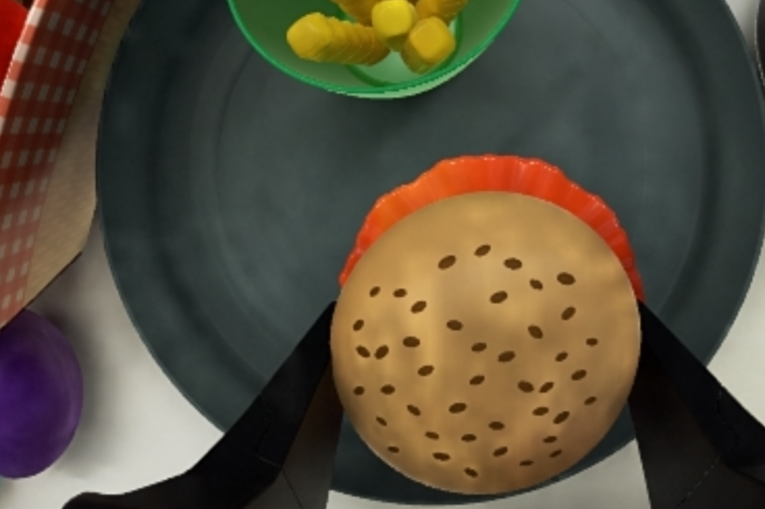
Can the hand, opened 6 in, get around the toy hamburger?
yes
